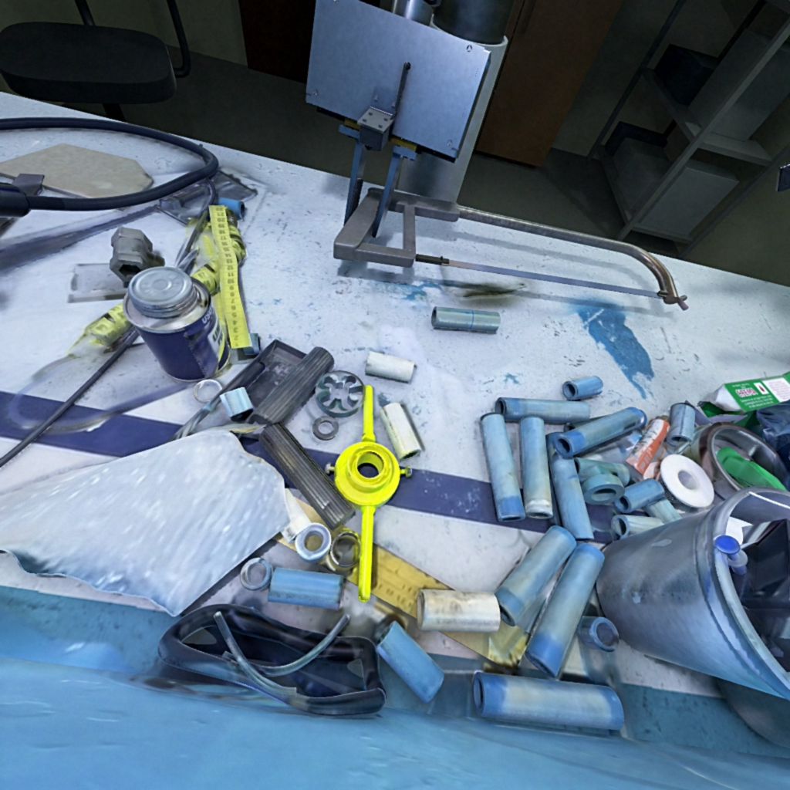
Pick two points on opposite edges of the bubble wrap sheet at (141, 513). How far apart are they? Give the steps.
Actual size: about 11.4 cm
Opposite edges: (124, 456), (173, 616)
Size in the image = sqrt((173 - 124)^2 + (616 - 456)^2) = 167 px
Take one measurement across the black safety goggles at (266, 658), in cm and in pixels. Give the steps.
Actual size: about 13.3 cm
Opposite edges: (157, 648), (378, 669)
Size in the image = sqrt((378 - 157)^2 + (669 - 648)^2) = 222 px
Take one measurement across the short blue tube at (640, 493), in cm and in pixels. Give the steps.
Actual size: about 5.0 cm
Opposite edges: (614, 506), (661, 484)
Size in the image = sqrt((661 - 614)^2 + (506 - 484)^2) = 52 px
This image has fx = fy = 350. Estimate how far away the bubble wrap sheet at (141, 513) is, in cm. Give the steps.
Distance = focal length * actual size / size in the image = 350 * 11.4 / 167 = 23.9 cm
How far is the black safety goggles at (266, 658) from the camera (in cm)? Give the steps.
Distance = focal length * actual size / size in the image = 350 * 13.3 / 222 = 21.0 cm
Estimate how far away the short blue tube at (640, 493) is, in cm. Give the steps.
Distance = focal length * actual size / size in the image = 350 * 5.0 / 52 = 33.7 cm
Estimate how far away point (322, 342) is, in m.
0.39
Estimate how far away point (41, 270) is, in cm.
37.5
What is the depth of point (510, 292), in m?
0.49
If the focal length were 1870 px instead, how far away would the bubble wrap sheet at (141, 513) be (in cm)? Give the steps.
Distance = focal length * actual size / size in the image = 1870 * 11.4 / 167 = 127.7 cm
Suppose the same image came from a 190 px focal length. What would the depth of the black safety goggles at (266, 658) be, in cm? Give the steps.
Distance = focal length * actual size / size in the image = 190 * 13.3 / 222 = 11.4 cm
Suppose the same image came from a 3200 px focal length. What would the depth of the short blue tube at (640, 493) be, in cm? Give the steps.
Distance = focal length * actual size / size in the image = 3200 * 5.0 / 52 = 307.7 cm
